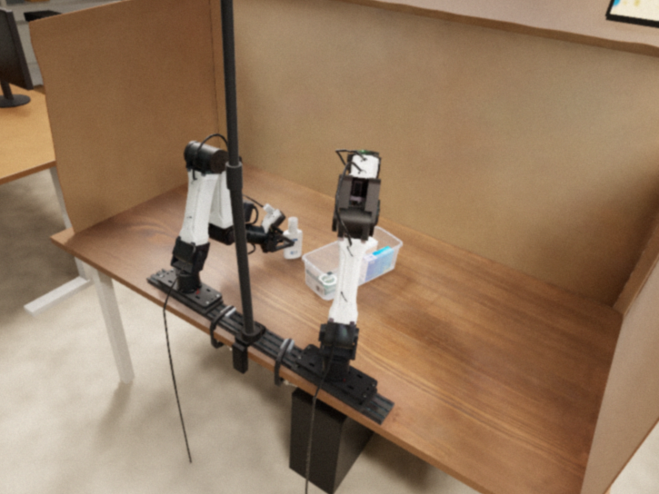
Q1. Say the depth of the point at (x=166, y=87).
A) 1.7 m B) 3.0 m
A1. A

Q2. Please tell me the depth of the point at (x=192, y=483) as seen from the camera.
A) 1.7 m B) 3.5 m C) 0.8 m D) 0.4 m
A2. A

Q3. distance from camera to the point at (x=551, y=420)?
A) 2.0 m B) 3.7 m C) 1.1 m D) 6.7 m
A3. C

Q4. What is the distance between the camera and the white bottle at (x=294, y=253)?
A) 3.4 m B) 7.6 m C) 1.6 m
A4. C

